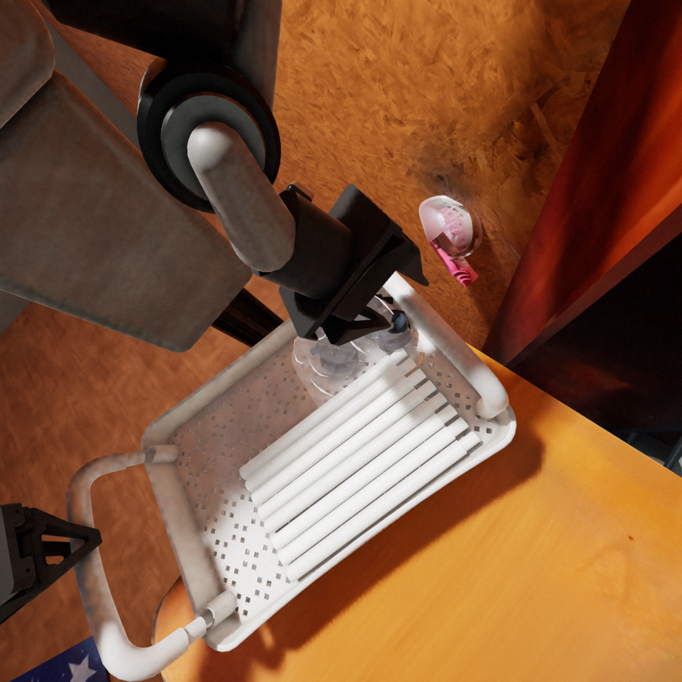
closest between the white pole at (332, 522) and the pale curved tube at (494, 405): the pale curved tube
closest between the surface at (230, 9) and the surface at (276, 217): the surface at (230, 9)
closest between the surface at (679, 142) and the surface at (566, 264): the surface at (679, 142)
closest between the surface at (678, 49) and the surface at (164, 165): the surface at (164, 165)
